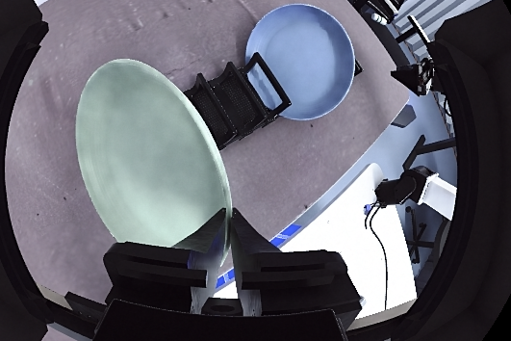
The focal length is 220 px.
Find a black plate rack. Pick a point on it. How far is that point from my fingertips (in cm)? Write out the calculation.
Where the fingertips would meet: pixel (229, 216), depth ≈ 13.3 cm
Black plate rack: pixel (234, 106), depth ≈ 35.9 cm
Ahead = object depth - fingertip depth = 35.9 - 13.3 = 22.6 cm
Right of the fingertips ≈ 0.8 cm
Down from the fingertips ≈ -12.0 cm
Straight-line distance = √(ahead² + right² + down²) = √(22.6² + 0.8² + (-12.0)²) = 25.6 cm
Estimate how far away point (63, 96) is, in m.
0.310
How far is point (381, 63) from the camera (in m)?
0.537
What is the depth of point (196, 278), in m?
0.047
